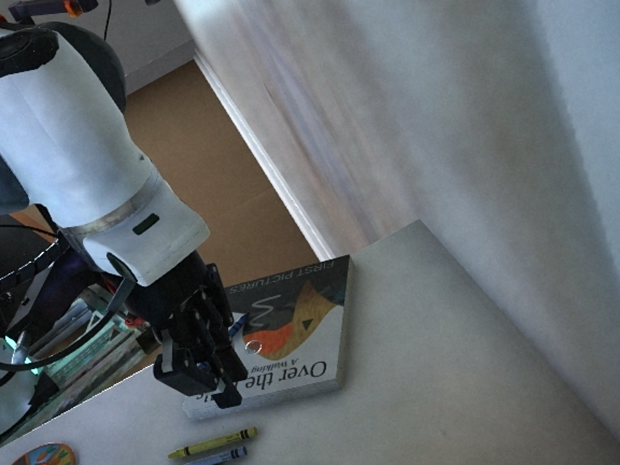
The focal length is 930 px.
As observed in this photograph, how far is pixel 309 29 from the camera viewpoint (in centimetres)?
104.4

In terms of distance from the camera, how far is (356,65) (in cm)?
88.6

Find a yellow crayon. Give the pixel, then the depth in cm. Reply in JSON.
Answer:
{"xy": [186, 450], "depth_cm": 85.4}

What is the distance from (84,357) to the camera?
1456 millimetres

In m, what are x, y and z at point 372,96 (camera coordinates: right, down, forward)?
(0.060, -0.130, 0.891)

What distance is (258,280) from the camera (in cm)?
101.1

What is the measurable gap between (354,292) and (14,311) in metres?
0.967

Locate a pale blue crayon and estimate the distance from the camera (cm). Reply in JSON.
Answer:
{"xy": [242, 450], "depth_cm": 82.5}

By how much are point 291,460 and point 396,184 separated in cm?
35.7

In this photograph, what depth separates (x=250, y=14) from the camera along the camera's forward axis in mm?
1552

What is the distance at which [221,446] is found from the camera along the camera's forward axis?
2.796 ft

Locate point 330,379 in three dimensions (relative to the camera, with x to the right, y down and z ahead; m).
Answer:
(0.019, 0.132, 0.839)

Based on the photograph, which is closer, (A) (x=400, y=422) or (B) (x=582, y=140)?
(B) (x=582, y=140)

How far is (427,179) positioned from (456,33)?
0.316 m

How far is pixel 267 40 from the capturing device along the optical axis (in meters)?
1.509

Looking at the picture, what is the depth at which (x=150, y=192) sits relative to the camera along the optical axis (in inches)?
27.27

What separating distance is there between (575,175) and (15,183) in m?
0.405

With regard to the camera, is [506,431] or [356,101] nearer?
[506,431]

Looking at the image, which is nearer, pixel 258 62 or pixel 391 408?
pixel 391 408
